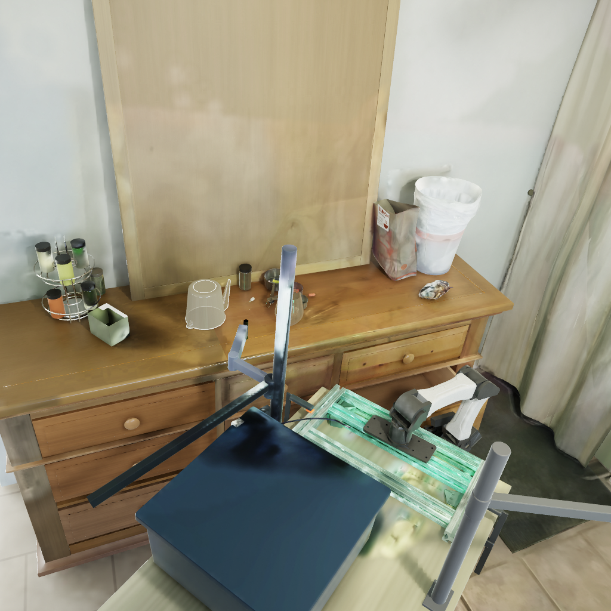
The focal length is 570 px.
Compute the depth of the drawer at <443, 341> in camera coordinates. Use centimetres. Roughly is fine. I'd say 213cm.
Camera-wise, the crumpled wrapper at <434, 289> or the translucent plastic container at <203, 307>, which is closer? The translucent plastic container is closest.
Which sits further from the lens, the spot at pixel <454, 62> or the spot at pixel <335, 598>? The spot at pixel <454, 62> is the more distant one.
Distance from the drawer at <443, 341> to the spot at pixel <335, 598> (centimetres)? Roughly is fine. My estimate is 111cm.
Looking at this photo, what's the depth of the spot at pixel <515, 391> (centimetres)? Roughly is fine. The depth is 298cm.
